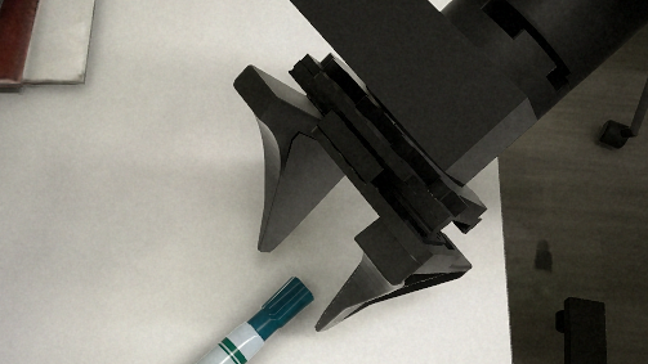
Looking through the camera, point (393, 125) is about twenty-two centimetres away.
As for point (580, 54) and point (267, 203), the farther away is point (267, 203).
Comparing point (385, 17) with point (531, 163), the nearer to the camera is point (385, 17).
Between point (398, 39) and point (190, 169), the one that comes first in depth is point (398, 39).
